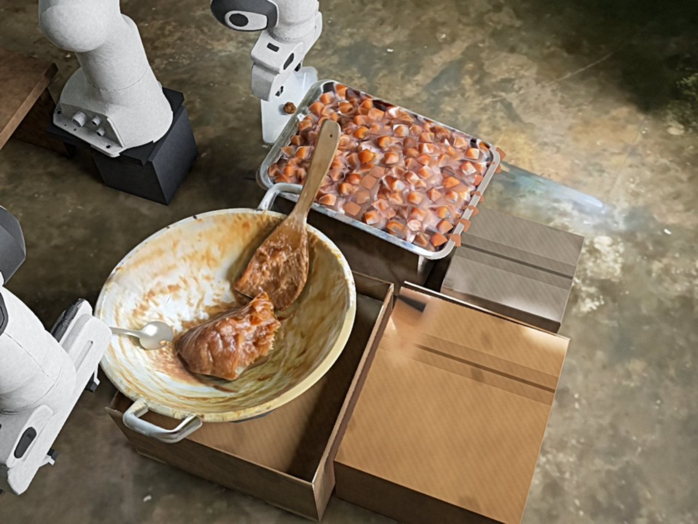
Now determine: the carton located at (466, 427) or the tray located at (316, 89), which is farther from the camera? Answer in a sentence.
The tray is the farther one.
What is the distance between the camera and the spot at pixel (212, 434)? Tell me briefly.
Approximately 1.28 m.
How far is the tray located at (316, 89) from the wooden spatula located at (262, 274)? Tell me briefly.
Looks like 0.37 m.
